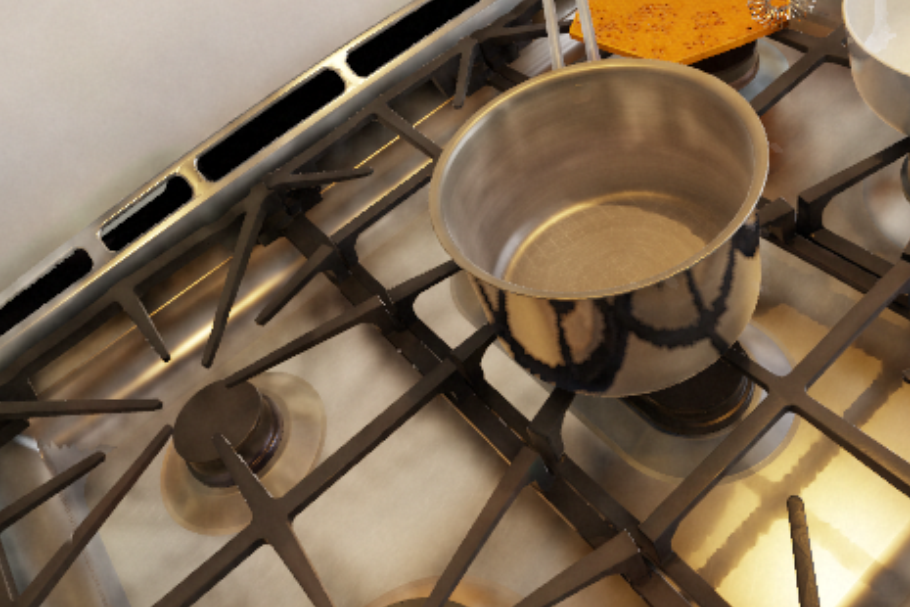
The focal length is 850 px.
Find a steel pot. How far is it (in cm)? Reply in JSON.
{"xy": [556, 181], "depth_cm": 54.5}
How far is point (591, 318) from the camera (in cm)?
39.6
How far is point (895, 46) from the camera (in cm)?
58.3
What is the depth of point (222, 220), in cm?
66.3
